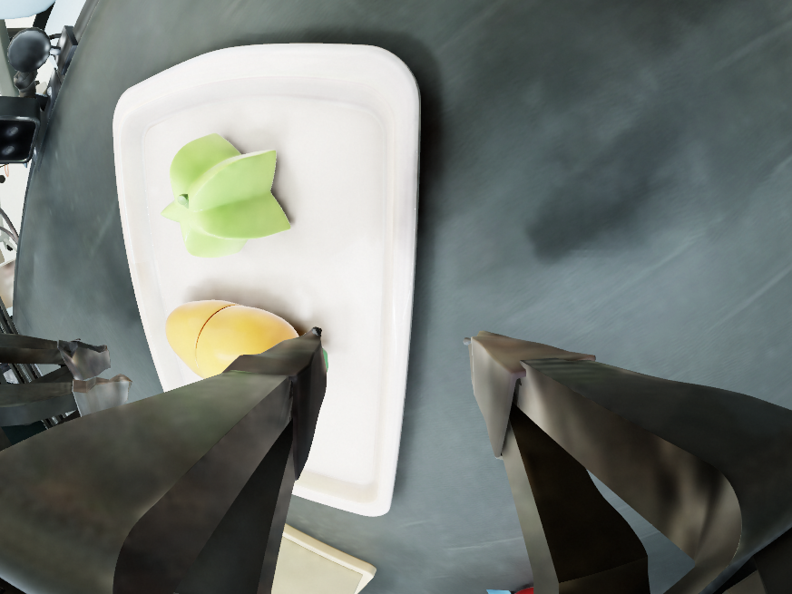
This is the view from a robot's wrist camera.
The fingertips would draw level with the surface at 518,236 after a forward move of 28 millimetres.
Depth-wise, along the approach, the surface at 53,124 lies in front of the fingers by 128 millimetres.
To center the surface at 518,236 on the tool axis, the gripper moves 41 millimetres right and 22 millimetres up.
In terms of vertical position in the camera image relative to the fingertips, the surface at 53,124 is further up.
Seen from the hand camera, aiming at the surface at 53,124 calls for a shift up.
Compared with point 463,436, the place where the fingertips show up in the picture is higher.
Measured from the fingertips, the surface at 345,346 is 58 millimetres away.
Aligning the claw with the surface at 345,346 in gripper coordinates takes 17 millimetres left and 30 millimetres down.
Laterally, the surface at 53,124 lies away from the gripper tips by 230 millimetres left.
